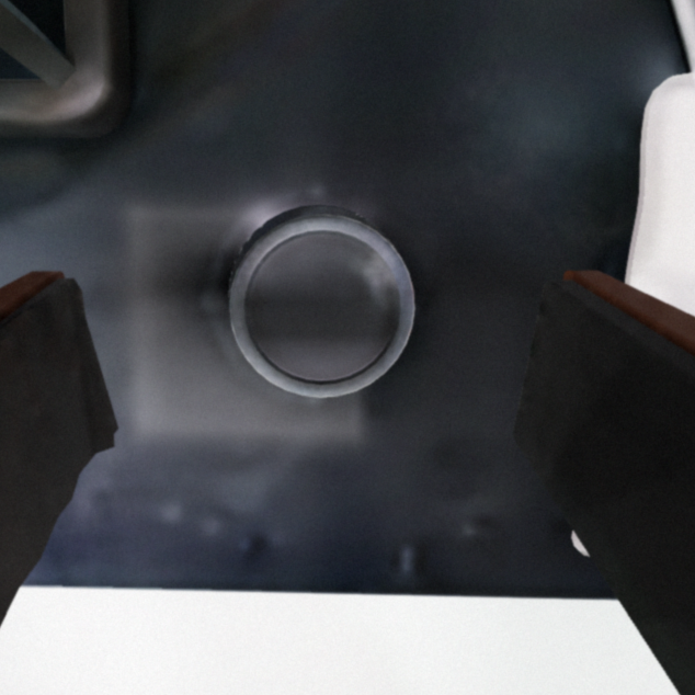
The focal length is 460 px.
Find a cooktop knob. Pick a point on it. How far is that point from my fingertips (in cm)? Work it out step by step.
Where the fingertips would meet: pixel (310, 362), depth ~ 6.5 cm
Cooktop knob: pixel (298, 297), depth ~ 10.4 cm
Ahead = object depth - fingertip depth = 10.4 - 6.5 = 3.9 cm
Right of the fingertips ~ -0.1 cm
Down from the fingertips ~ -0.9 cm
Distance = sqrt(ahead**2 + right**2 + down**2) = sqrt(3.9**2 + (-0.1)**2 + (-0.9)**2) = 4.0 cm
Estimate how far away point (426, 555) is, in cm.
13.8
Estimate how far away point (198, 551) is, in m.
0.14
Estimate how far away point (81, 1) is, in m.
0.11
